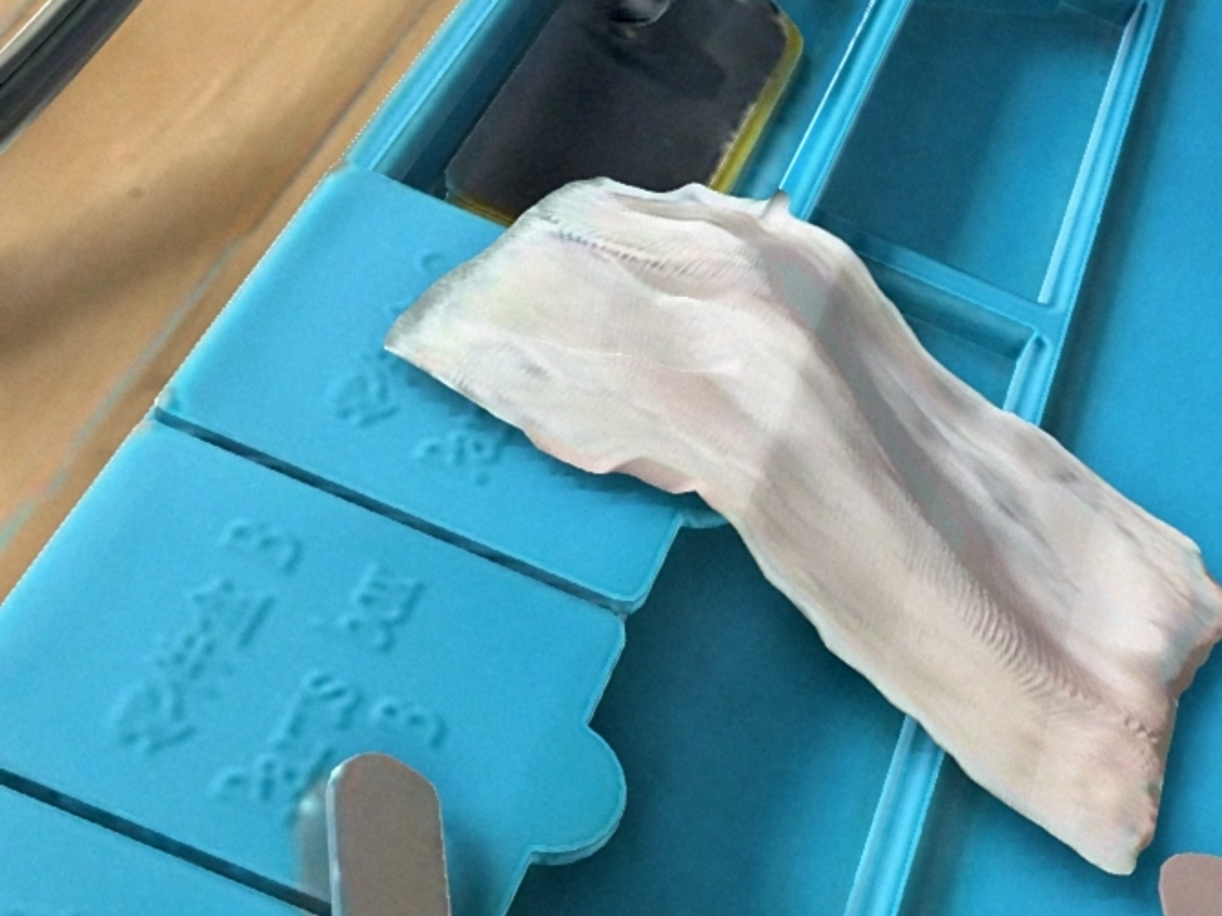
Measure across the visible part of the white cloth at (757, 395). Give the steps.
Actual size ≈ 8.7 cm
Edge pixels: (517, 219), (1178, 705)
Apparent size = √((1178 − 517)² + (705 − 219)²) = 820 px
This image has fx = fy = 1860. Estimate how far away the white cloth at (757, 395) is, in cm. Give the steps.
Depth = focal length × actual size ÷ apparent size = 1860 × 8.7 ÷ 820 = 19.7 cm
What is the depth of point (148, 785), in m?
0.153
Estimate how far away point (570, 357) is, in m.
0.187
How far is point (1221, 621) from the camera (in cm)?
21.0
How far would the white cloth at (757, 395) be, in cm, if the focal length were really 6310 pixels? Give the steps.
Depth = focal length × actual size ÷ apparent size = 6310 × 8.7 ÷ 820 = 66.9 cm
